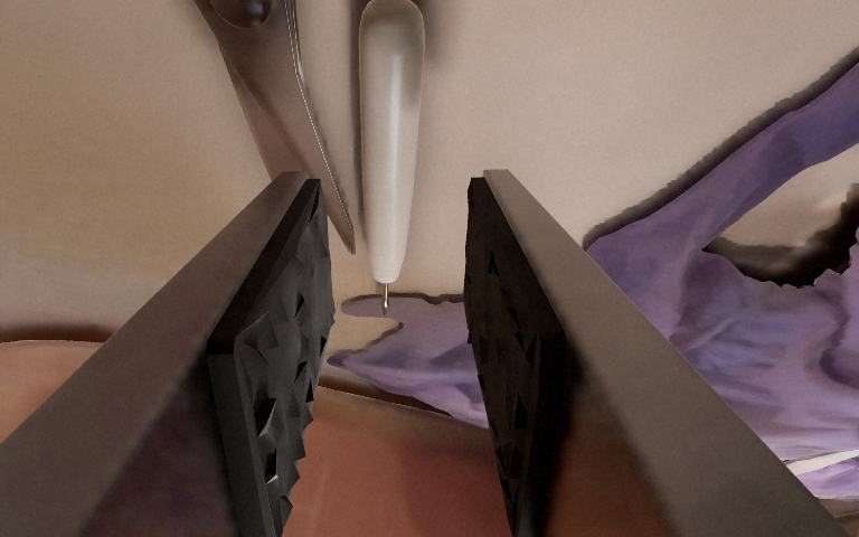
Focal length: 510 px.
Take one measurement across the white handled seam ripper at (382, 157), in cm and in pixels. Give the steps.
Physical size ≈ 1.0 cm
Opposite edges: (361, 157), (415, 157)
Size in pixels = 415 - 361 = 54 px
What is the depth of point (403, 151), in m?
0.094
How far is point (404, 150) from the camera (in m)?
0.094
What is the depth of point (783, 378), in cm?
16.5
